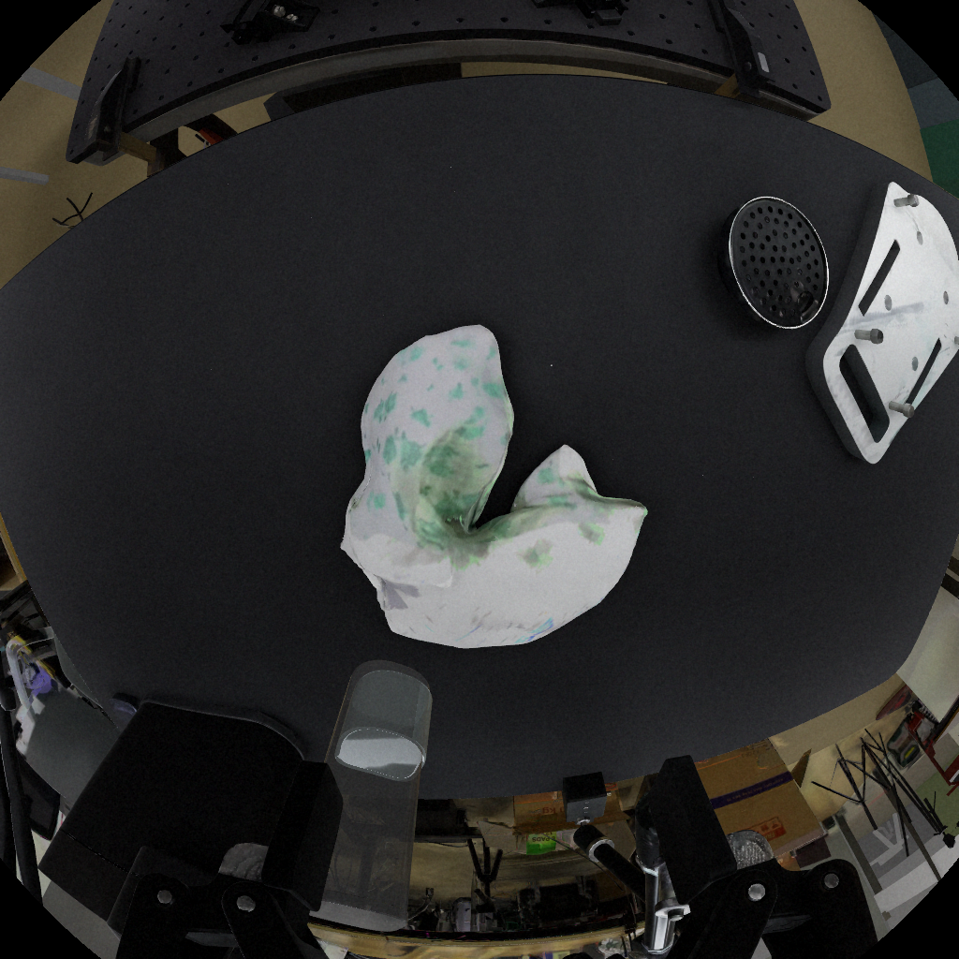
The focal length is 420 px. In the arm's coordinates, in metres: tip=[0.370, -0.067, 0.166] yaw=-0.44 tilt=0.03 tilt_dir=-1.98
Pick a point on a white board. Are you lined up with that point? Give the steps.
White board: at (908, 295)
Spot straight below the gripper: (487, 497)
Gap right in the picture ≈ 0.364 m
Gap up in the picture ≈ 0.190 m
Picture right, in the arm's axes = (cos(yaw), sin(yaw)) = (cos(-0.44), sin(-0.44)) = (0.905, -0.426)
Picture up, in the arm's axes = (-sin(yaw), cos(yaw)) = (0.426, 0.905)
Move = gap right * picture right + gap up * picture up = 0.364 * (0.905, -0.426) + 0.190 * (0.426, 0.905) = (0.410, 0.017) m
Target = tip + move = (0.370, -0.067) + (0.410, 0.017) = (0.780, -0.050) m
Distance to move = sqrt(0.410^2 + 0.017^2) = 0.410 m
Lined up (within 0.02 m)? 0.410 >= 0.02, so no
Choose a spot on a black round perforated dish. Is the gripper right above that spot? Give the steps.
Black round perforated dish: at (790, 287)
Spot straight below the gripper: (487, 497)
Gap right in the picture ≈ 0.196 m
Gap up in the picture ≈ 0.156 m
Picture right, in the arm's axes = (cos(yaw), sin(yaw)) = (cos(-0.44), sin(-0.44)) = (0.905, -0.426)
Picture up, in the arm's axes = (-sin(yaw), cos(yaw)) = (0.426, 0.905)
Move = gap right * picture right + gap up * picture up = 0.196 * (0.905, -0.426) + 0.156 * (0.426, 0.905) = (0.244, 0.058) m
Target = tip + move = (0.370, -0.067) + (0.244, 0.058) = (0.614, -0.009) m
Distance to move = sqrt(0.244^2 + 0.058^2) = 0.251 m
Lined up (within 0.02 m)? 0.251 >= 0.02, so no
